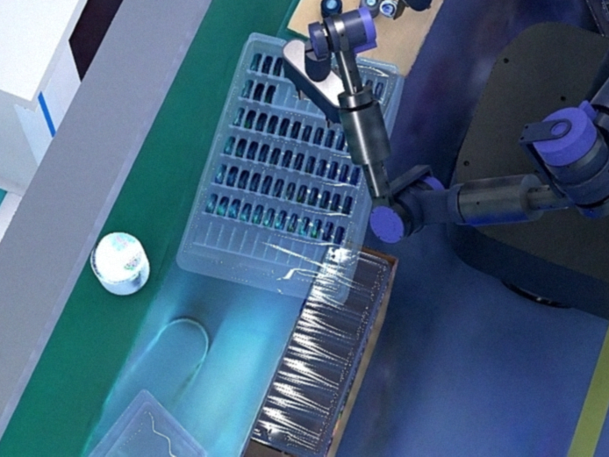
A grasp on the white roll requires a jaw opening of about 0.3 ft.
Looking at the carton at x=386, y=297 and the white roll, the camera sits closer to the white roll.
